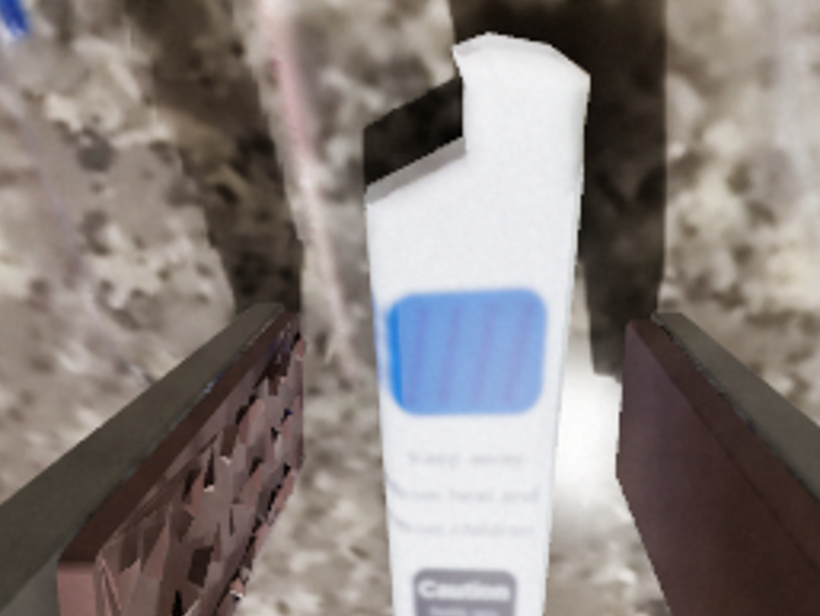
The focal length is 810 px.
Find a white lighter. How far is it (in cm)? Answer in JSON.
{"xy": [464, 592], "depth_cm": 10.6}
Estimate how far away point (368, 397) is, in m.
0.11
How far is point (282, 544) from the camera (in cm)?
11.9
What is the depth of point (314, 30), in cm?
8.9
